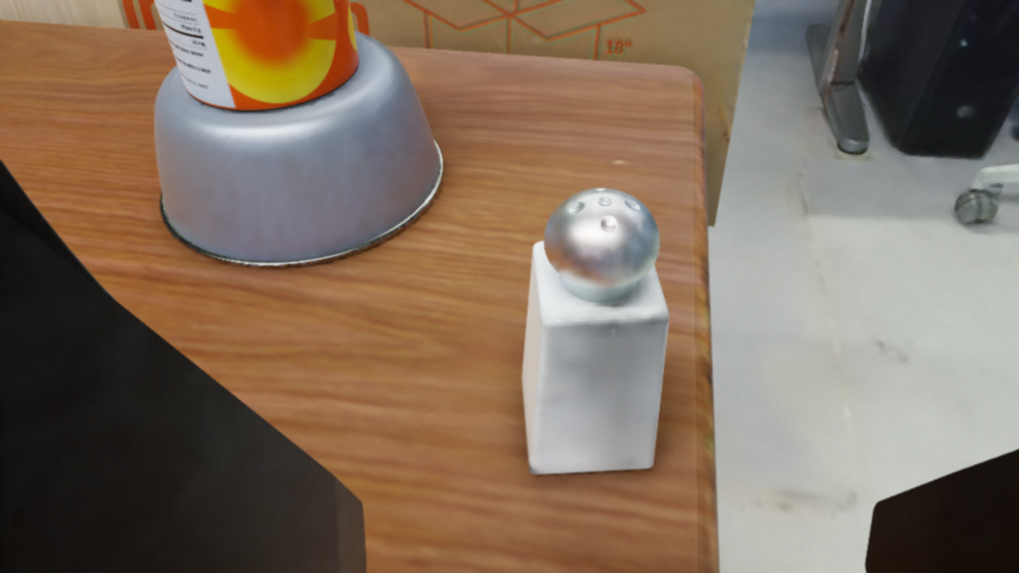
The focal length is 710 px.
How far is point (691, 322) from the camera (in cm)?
23.9
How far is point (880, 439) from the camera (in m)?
1.098
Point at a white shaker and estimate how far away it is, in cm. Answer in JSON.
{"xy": [573, 379], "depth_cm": 17.2}
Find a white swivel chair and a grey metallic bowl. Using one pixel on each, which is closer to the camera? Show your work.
White swivel chair: pixel (966, 205), depth ≈ 144.0 cm
Grey metallic bowl: pixel (312, 167), depth ≈ 24.7 cm
Depths: 24.7 < 144.0
Closer: grey metallic bowl
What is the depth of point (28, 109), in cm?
35.0
